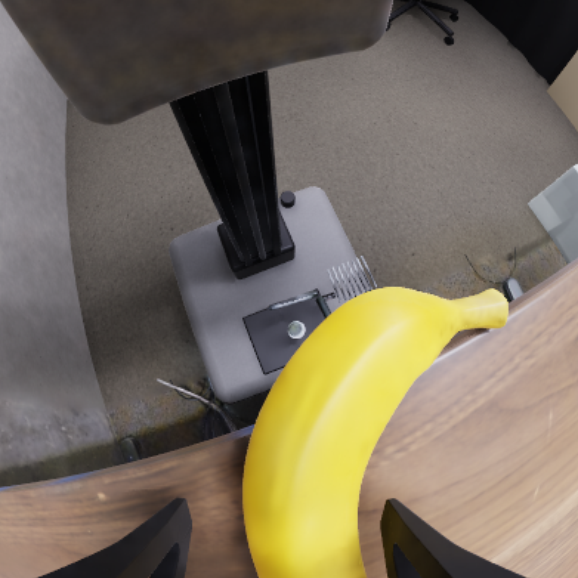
The vector from the spot at pixel (x=148, y=417) to the yellow banana at (x=290, y=516) has a length of 102.5 cm.
From the lens, the spot at pixel (x=148, y=417) is about 92.9 cm away.
Along the camera's viewing axis, the yellow banana at (x=290, y=516) is 7.4 cm out.
The spot at pixel (x=376, y=169) appears at a camera distance of 112.0 cm.
The z-distance from the camera to the spot at pixel (x=457, y=555) is 4.8 cm.
